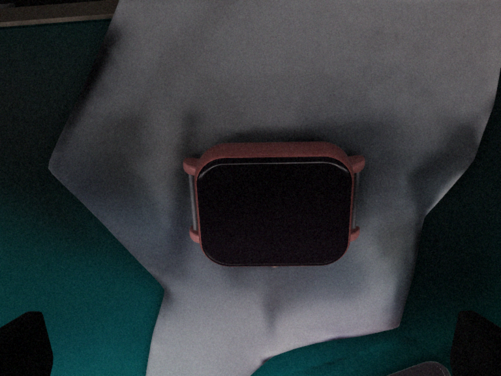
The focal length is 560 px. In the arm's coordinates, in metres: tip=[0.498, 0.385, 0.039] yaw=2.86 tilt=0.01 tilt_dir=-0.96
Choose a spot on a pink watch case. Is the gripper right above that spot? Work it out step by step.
Pink watch case: at (295, 209)
Spot straight below the gripper: (254, 205)
Gap right in the picture ≈ 0.012 m
Gap up in the picture ≈ -0.002 m
Picture right, in the arm's axes = (cos(yaw), sin(yaw)) = (cos(2.86), sin(2.86)) = (-0.961, 0.278)
Picture up, in the arm's axes = (-sin(yaw), cos(yaw)) = (-0.278, -0.961)
Move = gap right × picture right + gap up × picture up = 0.012 × (-0.961, 0.278) + (-0.002) × (-0.278, -0.961) = (-0.011, 0.005) m
Target = tip + move = (0.498, 0.385) + (-0.011, 0.005) = (0.487, 0.390) m
Length of the move = √((-0.011)² + 0.005²) = 0.012 m
Lined up (within 0.02 m)? 0.012 < 0.02, so yes
